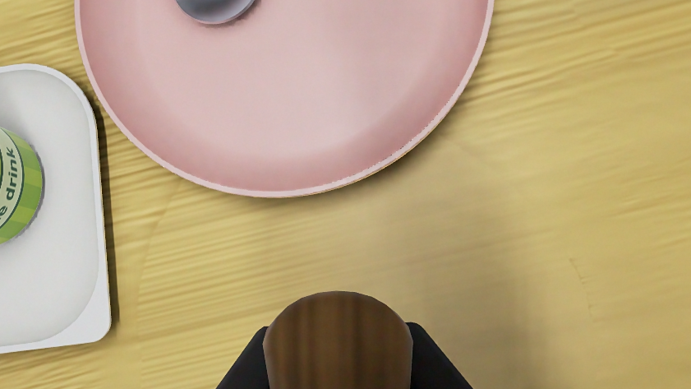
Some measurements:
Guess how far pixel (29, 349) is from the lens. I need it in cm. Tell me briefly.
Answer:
Close to 39.3 cm.
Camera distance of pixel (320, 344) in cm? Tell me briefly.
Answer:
About 7.9 cm.
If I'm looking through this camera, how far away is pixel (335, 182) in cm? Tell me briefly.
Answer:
About 36.9 cm.
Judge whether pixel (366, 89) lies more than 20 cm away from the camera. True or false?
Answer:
True.
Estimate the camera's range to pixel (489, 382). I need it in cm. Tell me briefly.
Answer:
Estimated at 38.1 cm.
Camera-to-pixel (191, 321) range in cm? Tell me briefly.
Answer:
40.1 cm, roughly.
